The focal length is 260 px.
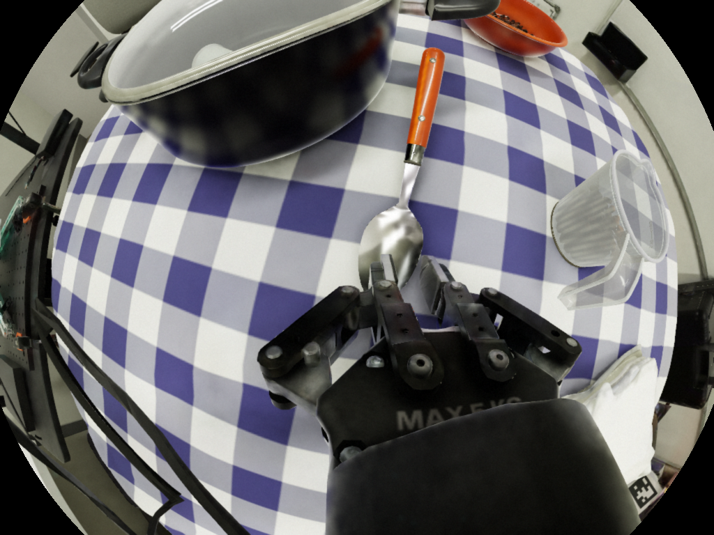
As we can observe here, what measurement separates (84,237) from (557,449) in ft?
1.297

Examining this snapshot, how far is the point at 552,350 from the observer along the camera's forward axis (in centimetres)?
8.5

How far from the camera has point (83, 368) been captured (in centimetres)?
16.8

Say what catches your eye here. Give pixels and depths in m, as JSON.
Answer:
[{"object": "clear measuring cup", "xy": [601, 226], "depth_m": 0.122}, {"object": "red bowl", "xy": [508, 42], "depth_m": 0.188}, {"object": "black pot", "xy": [280, 90], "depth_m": 0.113}, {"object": "spoon", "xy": [407, 246], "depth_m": 0.179}]

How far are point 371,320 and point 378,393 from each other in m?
0.053

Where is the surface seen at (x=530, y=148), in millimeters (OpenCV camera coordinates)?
(167, -115, 196)

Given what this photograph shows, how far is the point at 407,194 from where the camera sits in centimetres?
17.4

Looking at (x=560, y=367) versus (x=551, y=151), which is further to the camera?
(x=551, y=151)

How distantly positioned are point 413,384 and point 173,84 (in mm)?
158

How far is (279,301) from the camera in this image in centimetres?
17.9

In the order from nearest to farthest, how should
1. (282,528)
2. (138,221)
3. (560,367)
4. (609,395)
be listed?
(560,367), (609,395), (282,528), (138,221)

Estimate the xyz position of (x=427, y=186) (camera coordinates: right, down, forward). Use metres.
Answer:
(0.054, -0.062, 0.190)

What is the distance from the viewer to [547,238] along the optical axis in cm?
18.3

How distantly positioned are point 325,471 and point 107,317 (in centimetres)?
25.1

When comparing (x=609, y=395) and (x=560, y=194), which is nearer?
(x=609, y=395)

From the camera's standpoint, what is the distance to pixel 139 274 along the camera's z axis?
0.183m

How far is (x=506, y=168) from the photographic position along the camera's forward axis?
0.632 feet

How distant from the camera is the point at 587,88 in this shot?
216 millimetres
